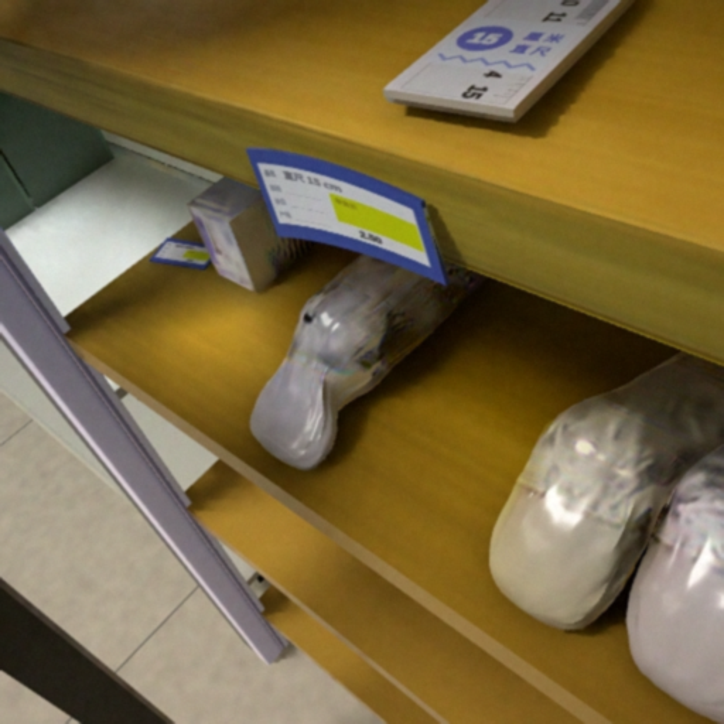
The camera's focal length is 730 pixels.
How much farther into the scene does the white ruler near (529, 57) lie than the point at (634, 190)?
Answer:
2.8cm
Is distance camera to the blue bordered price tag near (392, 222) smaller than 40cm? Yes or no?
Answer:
yes
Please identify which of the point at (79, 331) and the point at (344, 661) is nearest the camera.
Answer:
the point at (79, 331)
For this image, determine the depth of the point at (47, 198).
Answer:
98.9cm
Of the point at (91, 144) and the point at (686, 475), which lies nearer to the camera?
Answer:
the point at (686, 475)
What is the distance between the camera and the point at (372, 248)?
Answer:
18.7cm
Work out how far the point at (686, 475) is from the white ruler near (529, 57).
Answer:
24.3cm
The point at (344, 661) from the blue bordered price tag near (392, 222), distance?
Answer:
86.3cm
